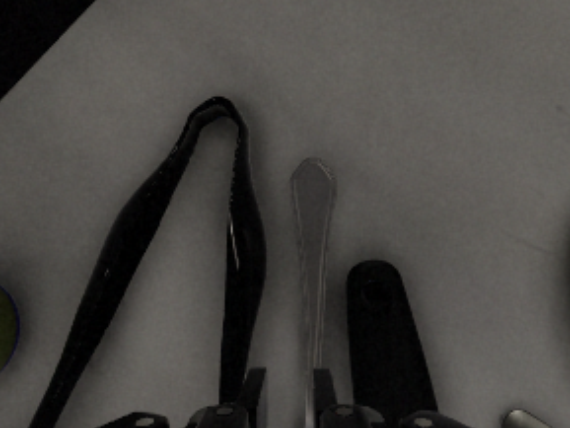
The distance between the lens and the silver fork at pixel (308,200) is 0.191 m.
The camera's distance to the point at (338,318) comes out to 0.191 m.
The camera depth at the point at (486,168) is 0.191 m.
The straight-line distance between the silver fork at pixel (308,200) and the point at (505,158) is 0.098 m.
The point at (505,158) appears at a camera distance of 0.190 m.
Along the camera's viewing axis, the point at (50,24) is 0.998 m out.
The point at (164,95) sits 0.200 m from the camera.
